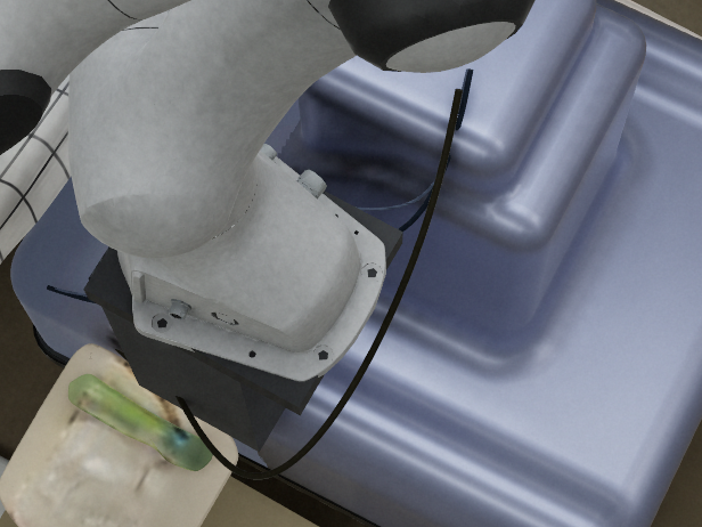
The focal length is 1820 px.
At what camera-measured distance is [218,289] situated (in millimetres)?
1399

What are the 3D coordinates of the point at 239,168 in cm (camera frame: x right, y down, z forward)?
(-6.9, -5.9, 113.8)

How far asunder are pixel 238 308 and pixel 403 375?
47.0 cm

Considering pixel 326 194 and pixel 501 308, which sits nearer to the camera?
pixel 326 194

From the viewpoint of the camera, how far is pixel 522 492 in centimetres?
178.8

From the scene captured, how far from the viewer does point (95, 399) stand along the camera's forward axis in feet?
6.182

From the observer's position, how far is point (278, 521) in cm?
199.0

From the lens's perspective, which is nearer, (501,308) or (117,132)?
(117,132)

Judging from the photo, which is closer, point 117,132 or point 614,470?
point 117,132

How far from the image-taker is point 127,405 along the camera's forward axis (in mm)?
1881

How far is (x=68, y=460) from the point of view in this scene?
6.148 ft

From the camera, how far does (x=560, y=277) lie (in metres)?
1.859

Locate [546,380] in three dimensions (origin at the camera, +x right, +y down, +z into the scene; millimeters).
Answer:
(198, 118, 1847)

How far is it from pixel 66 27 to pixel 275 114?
0.935 feet

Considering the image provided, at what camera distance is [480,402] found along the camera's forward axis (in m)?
1.841

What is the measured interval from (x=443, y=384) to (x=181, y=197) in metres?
0.773

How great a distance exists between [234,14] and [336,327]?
1.521ft
